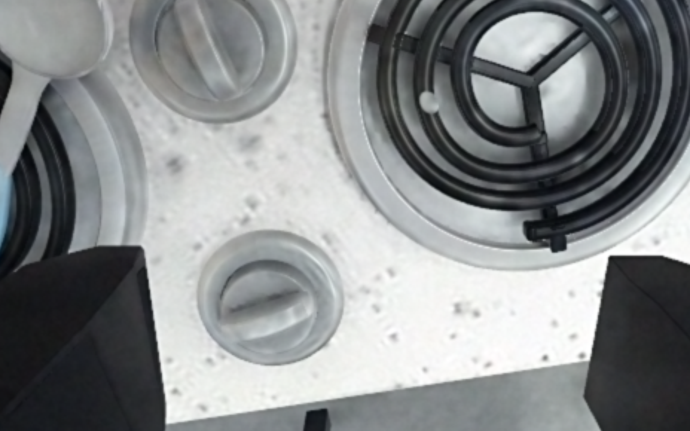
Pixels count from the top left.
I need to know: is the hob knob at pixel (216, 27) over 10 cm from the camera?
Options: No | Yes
Yes

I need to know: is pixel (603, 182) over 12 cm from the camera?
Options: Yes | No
Yes

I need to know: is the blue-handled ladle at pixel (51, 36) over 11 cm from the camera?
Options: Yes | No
Yes

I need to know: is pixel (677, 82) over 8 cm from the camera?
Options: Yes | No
Yes

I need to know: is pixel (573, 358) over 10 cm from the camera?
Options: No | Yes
Yes

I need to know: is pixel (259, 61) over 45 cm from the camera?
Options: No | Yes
No

